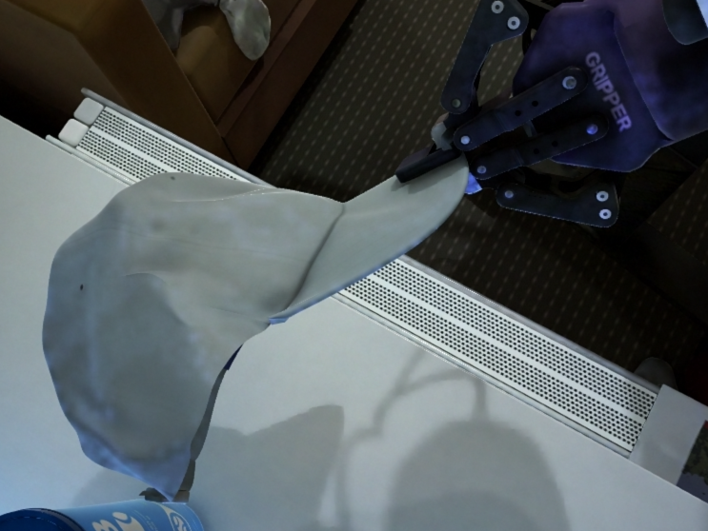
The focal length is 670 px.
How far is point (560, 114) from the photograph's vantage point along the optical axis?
308mm

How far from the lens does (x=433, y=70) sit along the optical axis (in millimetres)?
1516

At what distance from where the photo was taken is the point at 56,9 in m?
0.788

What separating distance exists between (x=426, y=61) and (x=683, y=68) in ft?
4.349

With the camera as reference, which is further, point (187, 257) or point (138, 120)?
point (138, 120)

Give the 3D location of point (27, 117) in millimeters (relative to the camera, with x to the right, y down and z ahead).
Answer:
(-760, -345, 1563)

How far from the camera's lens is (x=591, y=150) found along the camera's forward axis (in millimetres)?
313

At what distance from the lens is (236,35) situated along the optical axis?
1107 millimetres

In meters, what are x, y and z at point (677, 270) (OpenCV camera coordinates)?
(0.598, 0.010, 1.234)

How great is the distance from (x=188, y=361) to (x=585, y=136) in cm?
20.1

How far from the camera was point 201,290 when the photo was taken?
289 mm

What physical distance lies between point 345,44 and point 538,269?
68.3cm

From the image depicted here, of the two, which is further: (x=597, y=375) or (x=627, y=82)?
(x=597, y=375)

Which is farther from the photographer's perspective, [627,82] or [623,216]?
[623,216]

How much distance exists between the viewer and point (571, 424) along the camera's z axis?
69.8 cm

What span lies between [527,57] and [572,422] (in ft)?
1.627

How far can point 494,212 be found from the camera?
4.623 feet
